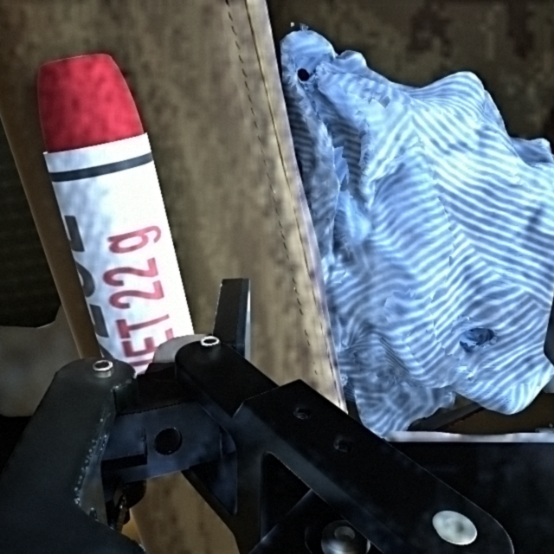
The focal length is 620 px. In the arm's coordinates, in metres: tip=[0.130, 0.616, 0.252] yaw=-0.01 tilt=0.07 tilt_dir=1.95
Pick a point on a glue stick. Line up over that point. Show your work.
Glue stick: at (131, 249)
Going straight down, the gripper lands at: (330, 166)
Offset right in the image ≈ -0.081 m
Offset up in the image ≈ 0.004 m
Image right, in the arm's axes = (cos(yaw), sin(yaw)) = (cos(-0.01), sin(-0.01)) = (1.000, -0.010)
Image up, in the arm's axes = (-sin(yaw), cos(yaw)) = (0.010, 1.000)
Move = offset right × image right + offset up × image up = -0.081 × (1.000, -0.010) + 0.004 × (0.010, 1.000) = (-0.081, 0.005) m
New position = tip + move = (0.130, 0.616) + (-0.081, 0.005) = (0.049, 0.621) m
Distance to move = √((-0.081)² + 0.005²) = 0.081 m
Lined up already (within 0.02 m)? 0.081 ≥ 0.02, so no
